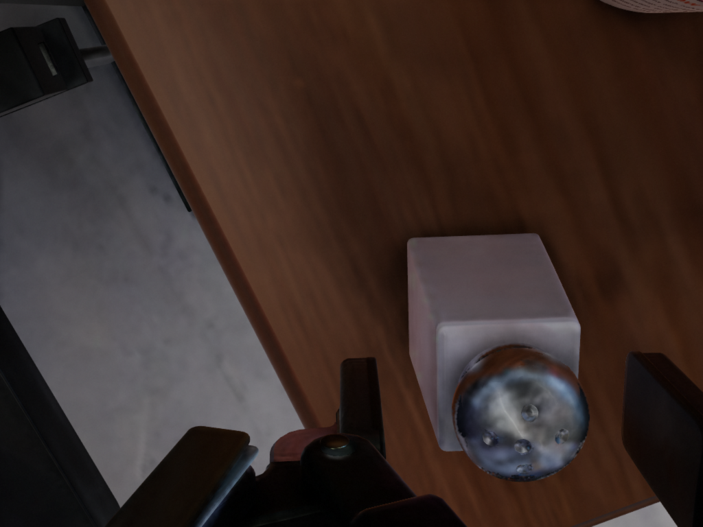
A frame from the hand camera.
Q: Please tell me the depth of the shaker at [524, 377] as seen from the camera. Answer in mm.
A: approximately 142 millimetres
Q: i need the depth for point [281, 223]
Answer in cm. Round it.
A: approximately 21 centimetres
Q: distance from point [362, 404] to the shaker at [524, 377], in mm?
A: approximately 29 millimetres
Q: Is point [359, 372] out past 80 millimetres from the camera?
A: yes
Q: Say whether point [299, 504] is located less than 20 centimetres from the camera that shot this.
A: yes
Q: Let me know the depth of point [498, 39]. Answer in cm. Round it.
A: approximately 20 centimetres
